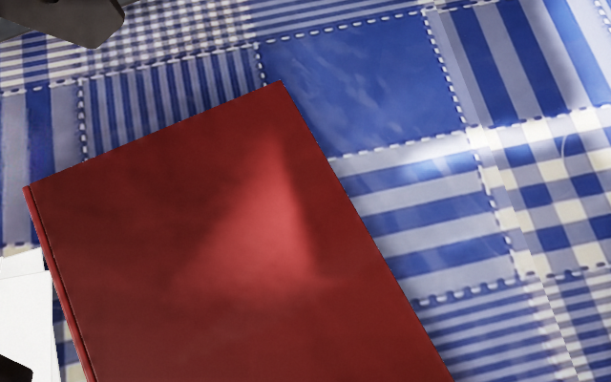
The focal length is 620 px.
camera to the spot at (44,303) distance pls
Use cm.
Answer: Roughly 21.6cm
camera to the spot at (98,15) distance pls
Use cm.
Answer: Roughly 15.3cm
camera to the spot at (61,292) distance pls
Use cm.
Answer: Roughly 20.9cm
camera to the spot at (177,247) distance pls
Use cm.
Answer: Roughly 21.5cm
camera to the spot at (309,222) distance pls
Use cm.
Answer: Roughly 21.9cm
